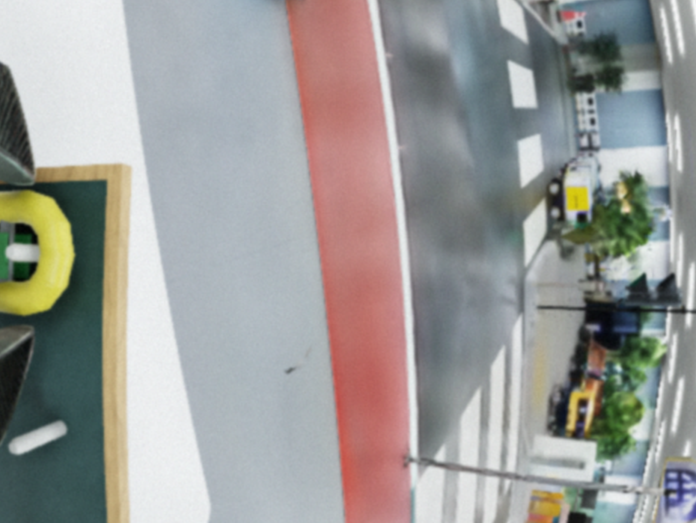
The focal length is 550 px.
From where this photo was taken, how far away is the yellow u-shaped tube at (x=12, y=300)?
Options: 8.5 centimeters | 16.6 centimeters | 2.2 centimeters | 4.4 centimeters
16.6 centimeters
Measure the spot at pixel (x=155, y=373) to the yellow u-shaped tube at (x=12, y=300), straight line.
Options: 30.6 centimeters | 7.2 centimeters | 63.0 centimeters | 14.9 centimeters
30.6 centimeters
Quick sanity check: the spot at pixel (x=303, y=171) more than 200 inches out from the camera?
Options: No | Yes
No
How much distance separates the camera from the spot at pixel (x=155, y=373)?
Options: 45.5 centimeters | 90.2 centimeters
45.5 centimeters
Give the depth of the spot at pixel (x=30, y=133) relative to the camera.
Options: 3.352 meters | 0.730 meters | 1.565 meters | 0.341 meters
0.341 meters
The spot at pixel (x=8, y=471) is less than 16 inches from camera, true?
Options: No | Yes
Yes
